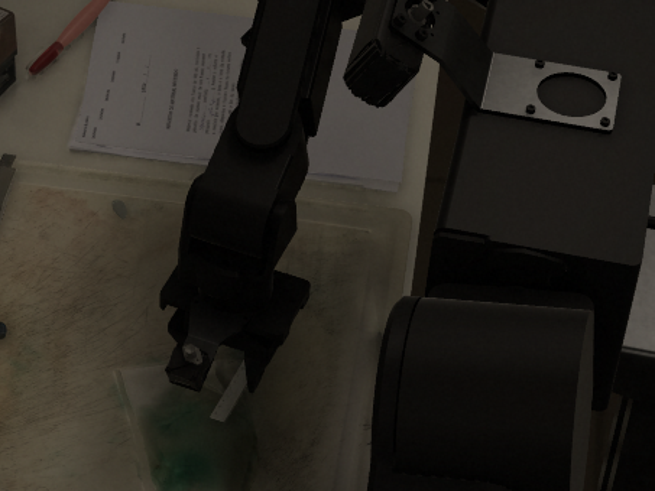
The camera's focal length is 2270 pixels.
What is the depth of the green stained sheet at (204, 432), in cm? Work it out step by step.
Actual span: about 9.1 cm
Opposite edges: (143, 444), (254, 423)
Span in the image = sqrt((254 - 143)^2 + (444 - 423)^2) = 113 px
Depth = focal length * actual span / span in the image = 2270 * 9.1 / 113 = 182.8 cm
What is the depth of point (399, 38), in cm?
127.5
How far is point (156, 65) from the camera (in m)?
2.14
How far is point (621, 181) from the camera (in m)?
1.26
